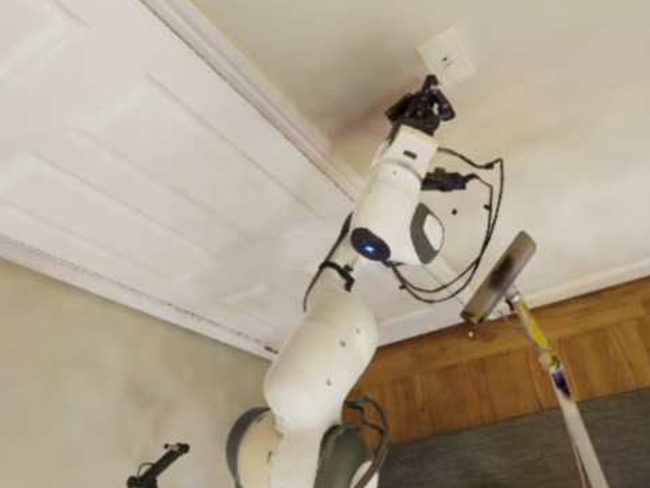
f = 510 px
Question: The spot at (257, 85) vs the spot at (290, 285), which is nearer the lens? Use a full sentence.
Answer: When the spot at (257, 85) and the spot at (290, 285) are compared by distance to the camera, the closer is the spot at (257, 85).

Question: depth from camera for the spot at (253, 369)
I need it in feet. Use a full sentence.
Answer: The estimated depth of the spot at (253, 369) from the camera is 7.1 feet.

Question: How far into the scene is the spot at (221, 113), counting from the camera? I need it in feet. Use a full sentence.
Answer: The distance from the camera to the spot at (221, 113) is 3.4 feet.

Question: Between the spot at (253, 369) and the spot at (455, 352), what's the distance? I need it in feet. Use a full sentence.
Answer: The straight-line distance between the spot at (253, 369) and the spot at (455, 352) is 2.8 feet.

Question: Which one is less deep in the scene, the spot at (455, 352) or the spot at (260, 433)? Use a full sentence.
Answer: The nearer to the camera, of the spot at (455, 352) and the spot at (260, 433), is the spot at (260, 433).

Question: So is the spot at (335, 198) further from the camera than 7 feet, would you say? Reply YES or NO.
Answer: NO

